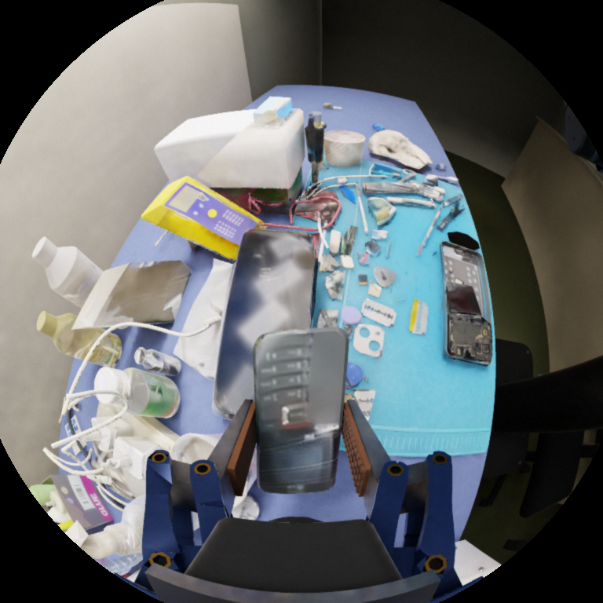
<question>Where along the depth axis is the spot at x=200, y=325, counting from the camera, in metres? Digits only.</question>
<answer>0.256</answer>
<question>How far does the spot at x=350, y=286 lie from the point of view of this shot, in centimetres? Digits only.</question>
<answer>26.7</answer>
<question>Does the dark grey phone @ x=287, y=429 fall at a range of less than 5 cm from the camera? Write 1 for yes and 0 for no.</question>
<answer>0</answer>
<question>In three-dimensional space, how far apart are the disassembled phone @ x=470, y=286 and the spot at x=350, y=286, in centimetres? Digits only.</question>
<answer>17.2</answer>
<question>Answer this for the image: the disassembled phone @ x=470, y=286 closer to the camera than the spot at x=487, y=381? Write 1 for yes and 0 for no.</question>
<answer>0</answer>
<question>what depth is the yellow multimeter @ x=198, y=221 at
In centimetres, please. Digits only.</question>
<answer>23.7</answer>
